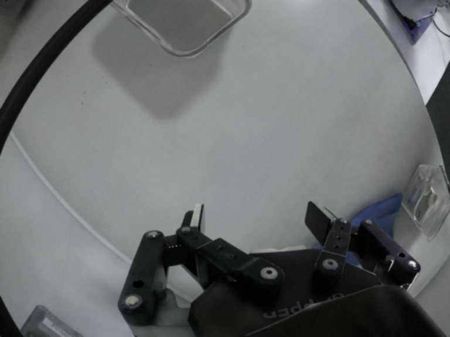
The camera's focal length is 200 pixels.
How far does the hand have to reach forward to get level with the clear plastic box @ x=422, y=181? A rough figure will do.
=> 5cm
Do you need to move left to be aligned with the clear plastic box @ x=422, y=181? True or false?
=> false
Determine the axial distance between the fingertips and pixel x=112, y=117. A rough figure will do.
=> 9cm
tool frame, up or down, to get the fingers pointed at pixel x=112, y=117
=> up
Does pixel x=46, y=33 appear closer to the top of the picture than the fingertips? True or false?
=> true
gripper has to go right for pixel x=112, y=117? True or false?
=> false
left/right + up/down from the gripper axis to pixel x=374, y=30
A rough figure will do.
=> right by 21cm and up by 24cm
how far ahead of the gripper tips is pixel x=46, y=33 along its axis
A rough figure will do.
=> 9cm
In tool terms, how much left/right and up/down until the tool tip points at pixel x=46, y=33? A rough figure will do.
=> left by 33cm and up by 25cm
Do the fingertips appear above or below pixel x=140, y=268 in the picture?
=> above
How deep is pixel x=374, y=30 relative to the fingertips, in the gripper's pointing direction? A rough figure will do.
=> 8cm
